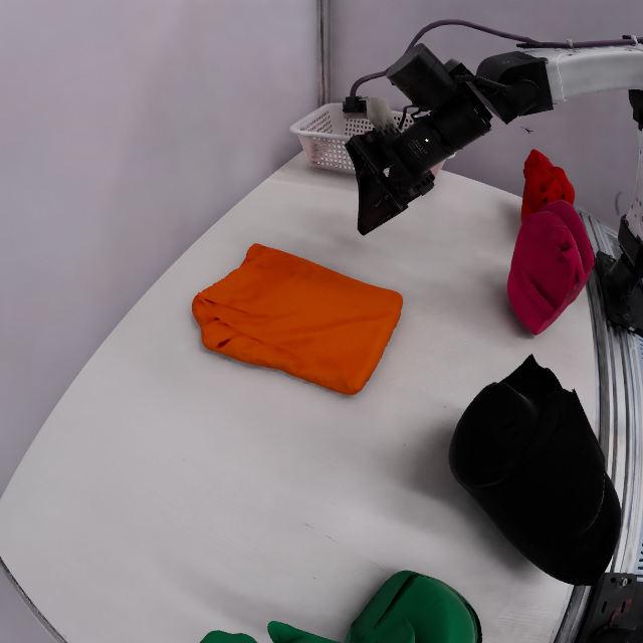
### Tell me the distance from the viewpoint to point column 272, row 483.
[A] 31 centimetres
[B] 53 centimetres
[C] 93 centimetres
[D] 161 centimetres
[A]

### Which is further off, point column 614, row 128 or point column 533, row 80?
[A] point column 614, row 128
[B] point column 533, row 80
[A]

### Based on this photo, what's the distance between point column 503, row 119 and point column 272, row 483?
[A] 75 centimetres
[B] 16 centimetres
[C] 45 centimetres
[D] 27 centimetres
[C]

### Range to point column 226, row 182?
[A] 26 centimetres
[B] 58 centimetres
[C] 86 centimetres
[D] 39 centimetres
[B]

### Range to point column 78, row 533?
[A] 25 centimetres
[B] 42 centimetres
[A]

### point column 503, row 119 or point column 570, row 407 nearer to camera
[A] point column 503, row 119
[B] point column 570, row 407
[B]

